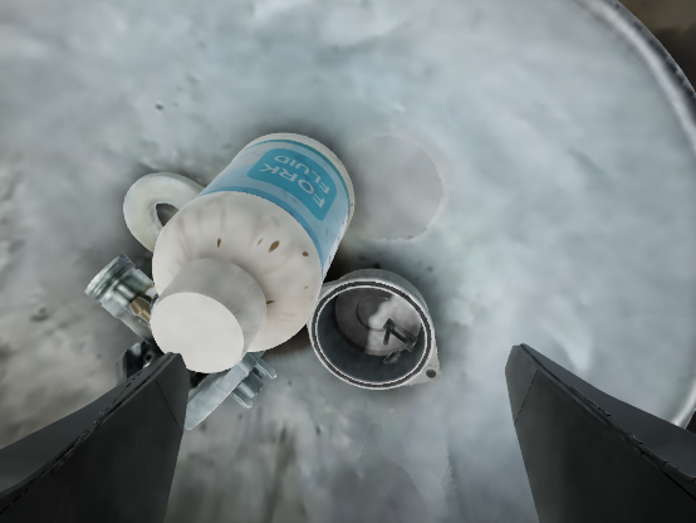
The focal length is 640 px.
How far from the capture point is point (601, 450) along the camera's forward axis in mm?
99

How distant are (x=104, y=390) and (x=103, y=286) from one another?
62 mm

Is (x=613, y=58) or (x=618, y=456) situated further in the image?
(x=613, y=58)

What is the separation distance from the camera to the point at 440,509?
274mm

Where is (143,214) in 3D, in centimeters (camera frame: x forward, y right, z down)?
(28.5, -9.0, -2.1)

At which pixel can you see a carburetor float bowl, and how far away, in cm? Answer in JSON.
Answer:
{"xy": [371, 335], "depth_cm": 30.1}

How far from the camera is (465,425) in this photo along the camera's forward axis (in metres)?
0.284

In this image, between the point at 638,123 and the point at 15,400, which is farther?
the point at 15,400

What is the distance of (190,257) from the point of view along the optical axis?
198 millimetres

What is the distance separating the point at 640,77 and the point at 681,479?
105 mm

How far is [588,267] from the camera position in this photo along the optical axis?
23.0cm

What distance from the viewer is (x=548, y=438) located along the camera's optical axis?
12.3 cm

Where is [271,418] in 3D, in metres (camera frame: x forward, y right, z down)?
(0.321, -0.038, 0.078)

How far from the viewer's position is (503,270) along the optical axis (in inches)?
10.52

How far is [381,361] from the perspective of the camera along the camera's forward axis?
0.301 meters

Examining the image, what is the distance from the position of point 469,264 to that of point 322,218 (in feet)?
0.265

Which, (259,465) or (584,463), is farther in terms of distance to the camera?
(259,465)

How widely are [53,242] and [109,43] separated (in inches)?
3.86
